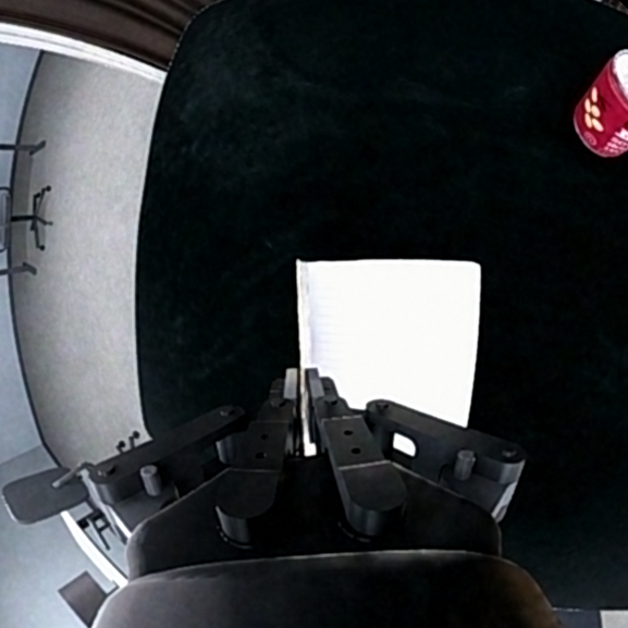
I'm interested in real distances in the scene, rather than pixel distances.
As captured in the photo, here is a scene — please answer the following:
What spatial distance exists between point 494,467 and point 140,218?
1.487 ft

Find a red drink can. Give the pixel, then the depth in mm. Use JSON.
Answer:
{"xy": [598, 135], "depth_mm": 131}

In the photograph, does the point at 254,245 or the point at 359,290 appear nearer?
the point at 359,290

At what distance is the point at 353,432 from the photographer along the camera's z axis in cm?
8.1

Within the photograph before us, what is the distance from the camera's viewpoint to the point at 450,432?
85 millimetres

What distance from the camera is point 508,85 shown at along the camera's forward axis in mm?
173

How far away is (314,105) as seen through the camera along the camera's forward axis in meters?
0.25

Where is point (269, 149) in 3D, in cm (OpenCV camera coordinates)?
(-4.3, -16.1, 27.4)

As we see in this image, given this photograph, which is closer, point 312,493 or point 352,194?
point 312,493

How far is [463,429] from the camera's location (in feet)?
0.28

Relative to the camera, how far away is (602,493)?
18.1 cm

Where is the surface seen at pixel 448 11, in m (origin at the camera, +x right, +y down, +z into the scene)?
(0.124, -0.280, 0.171)

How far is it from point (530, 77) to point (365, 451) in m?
0.30

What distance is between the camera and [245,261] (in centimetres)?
30.8

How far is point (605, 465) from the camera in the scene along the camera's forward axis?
0.590 ft

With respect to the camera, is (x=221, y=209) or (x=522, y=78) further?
(x=221, y=209)

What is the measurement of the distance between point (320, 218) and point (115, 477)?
0.25 meters

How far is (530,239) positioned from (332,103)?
8.02 inches
